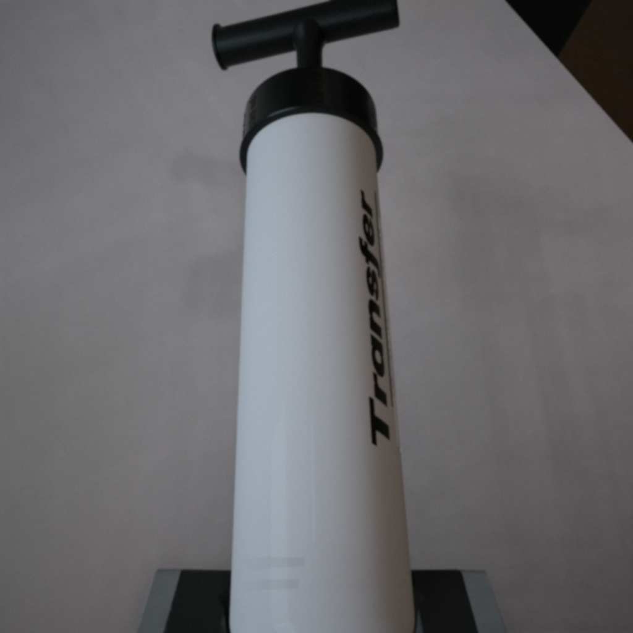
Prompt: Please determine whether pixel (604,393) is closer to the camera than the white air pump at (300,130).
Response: nope

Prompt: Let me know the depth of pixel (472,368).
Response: around 200 mm

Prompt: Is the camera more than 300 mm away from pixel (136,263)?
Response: nope

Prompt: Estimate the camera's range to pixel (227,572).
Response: around 113 mm

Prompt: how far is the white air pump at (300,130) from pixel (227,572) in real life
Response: around 100 mm

